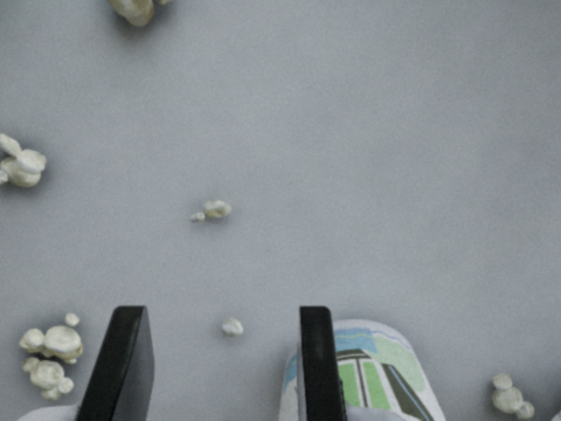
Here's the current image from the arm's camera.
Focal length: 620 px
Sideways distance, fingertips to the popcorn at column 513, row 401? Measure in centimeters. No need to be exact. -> 12 centimeters right
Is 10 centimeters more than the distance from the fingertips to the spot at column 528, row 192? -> no
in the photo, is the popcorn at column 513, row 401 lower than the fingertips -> yes
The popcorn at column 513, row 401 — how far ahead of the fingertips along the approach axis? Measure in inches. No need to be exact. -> around 4 inches
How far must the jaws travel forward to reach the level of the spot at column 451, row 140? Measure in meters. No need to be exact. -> around 0.10 meters
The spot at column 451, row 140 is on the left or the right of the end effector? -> right
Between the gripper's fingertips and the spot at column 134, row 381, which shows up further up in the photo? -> the gripper's fingertips
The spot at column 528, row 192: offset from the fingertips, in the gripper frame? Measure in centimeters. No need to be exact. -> 11 centimeters right, 2 centimeters down and 10 centimeters forward
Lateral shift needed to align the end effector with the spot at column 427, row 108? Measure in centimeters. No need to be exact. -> 7 centimeters right
